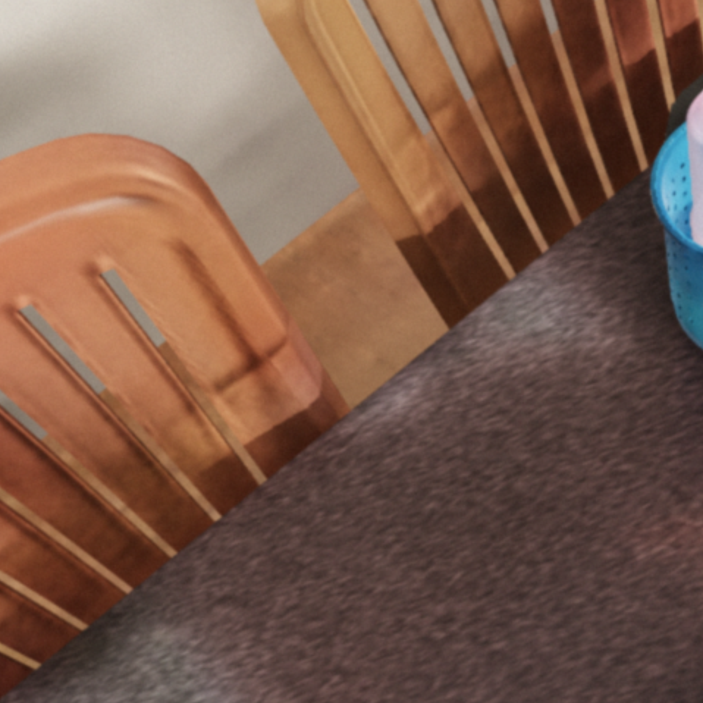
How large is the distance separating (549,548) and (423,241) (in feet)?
0.991

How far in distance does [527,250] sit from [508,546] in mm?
345

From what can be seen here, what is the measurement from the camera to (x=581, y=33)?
71.5 cm

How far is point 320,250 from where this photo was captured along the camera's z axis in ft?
5.105

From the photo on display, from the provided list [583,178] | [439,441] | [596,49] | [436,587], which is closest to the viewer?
[436,587]

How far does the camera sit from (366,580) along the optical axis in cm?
53.0

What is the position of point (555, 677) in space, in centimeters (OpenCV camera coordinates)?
(9.9, 15.7, 47.8)

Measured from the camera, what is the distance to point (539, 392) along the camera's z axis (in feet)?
1.807

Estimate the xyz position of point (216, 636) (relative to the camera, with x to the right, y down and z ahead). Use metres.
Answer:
(-0.074, 0.156, 0.541)

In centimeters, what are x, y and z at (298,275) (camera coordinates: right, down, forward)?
(-8.4, -12.1, 154.5)

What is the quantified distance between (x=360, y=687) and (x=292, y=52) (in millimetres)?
379

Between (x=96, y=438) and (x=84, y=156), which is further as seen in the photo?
(x=96, y=438)

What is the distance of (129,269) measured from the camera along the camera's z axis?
509mm

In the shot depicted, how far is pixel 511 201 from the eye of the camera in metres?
0.767

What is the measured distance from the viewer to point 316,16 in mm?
579

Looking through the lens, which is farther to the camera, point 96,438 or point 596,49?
point 596,49

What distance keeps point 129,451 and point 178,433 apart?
0.031 meters

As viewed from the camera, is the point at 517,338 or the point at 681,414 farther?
the point at 517,338

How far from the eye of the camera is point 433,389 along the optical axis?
0.572 meters

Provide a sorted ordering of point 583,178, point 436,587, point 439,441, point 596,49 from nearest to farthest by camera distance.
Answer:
point 436,587 < point 439,441 < point 596,49 < point 583,178

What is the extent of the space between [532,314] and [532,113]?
106.3 centimetres

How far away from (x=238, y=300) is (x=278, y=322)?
0.041 meters

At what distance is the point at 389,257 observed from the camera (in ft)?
4.947
